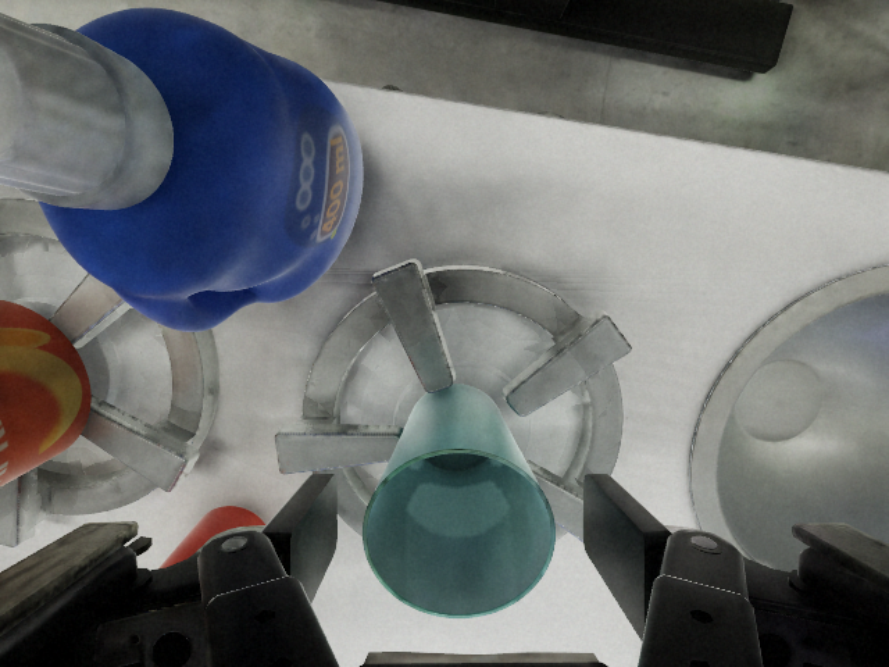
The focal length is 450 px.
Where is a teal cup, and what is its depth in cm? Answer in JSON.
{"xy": [436, 507], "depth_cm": 15.8}
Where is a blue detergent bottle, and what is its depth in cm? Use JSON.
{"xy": [184, 264], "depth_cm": 8.4}
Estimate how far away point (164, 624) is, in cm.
7.1
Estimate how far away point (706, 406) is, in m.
0.189
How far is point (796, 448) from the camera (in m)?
0.258
